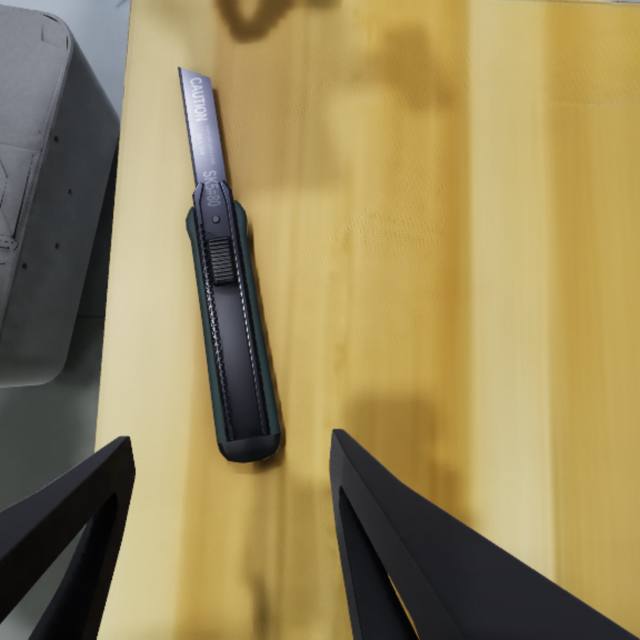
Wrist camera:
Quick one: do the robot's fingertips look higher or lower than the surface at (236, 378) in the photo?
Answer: Lower
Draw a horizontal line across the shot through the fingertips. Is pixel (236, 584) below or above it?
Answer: Below
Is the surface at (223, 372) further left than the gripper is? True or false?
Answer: True
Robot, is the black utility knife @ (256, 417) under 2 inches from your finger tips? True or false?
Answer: False
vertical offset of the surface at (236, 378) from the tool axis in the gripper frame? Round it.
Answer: Down 2 inches
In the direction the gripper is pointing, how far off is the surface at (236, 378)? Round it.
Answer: 4 inches
